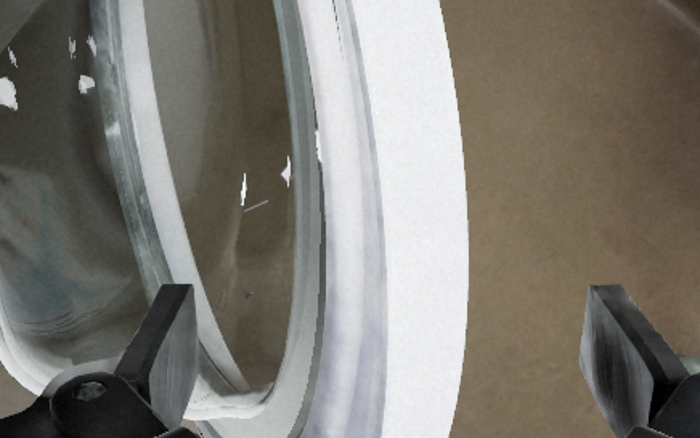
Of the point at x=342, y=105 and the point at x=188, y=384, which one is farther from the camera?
the point at x=342, y=105
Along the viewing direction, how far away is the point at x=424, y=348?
268 mm
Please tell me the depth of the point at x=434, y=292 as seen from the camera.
262 mm
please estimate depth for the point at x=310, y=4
243 mm
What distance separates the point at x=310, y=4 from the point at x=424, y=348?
130 mm
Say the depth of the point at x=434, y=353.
272 mm
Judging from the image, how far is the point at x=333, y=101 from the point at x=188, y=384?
124 mm
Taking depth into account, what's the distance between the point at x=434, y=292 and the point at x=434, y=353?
26 mm
